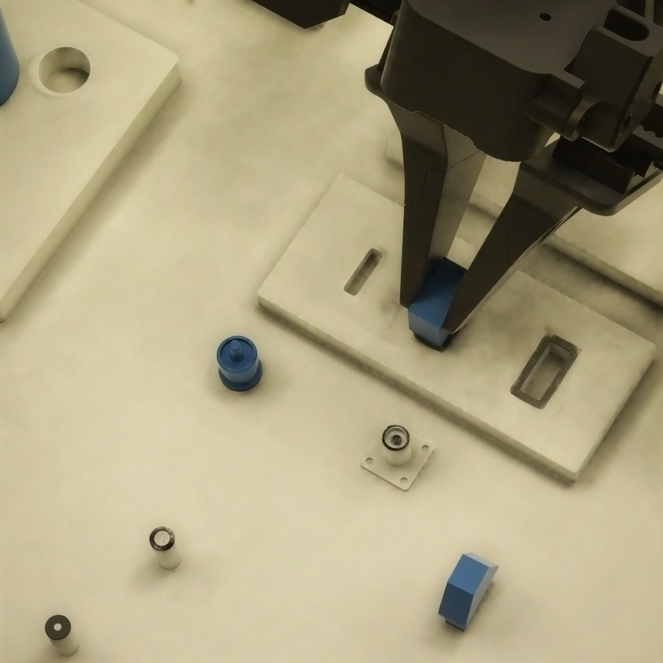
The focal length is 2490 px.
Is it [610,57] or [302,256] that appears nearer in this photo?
[610,57]

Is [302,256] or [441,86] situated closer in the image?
[441,86]

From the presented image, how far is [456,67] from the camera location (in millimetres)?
646

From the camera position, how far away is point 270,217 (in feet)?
2.62

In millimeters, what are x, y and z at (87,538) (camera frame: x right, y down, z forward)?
(-75, 63, 760)

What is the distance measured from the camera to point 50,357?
2.574ft

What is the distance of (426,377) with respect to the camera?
0.77 meters

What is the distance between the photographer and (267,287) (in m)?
0.78

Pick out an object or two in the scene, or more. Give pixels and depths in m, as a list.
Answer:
- small blue connector [243, 362]: 0.766 m
- narrow blue block [454, 604]: 0.726 m

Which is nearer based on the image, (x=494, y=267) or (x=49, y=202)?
(x=494, y=267)

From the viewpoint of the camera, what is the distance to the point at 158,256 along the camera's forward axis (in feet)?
2.61

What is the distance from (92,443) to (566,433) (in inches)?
5.77

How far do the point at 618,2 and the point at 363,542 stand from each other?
0.19 metres

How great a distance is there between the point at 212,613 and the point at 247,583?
14 millimetres

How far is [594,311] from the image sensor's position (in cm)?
78.1

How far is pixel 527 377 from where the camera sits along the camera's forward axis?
76.5cm

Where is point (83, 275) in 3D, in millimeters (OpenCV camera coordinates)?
(-79, -18, 795)

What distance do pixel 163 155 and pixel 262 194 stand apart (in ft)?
0.12
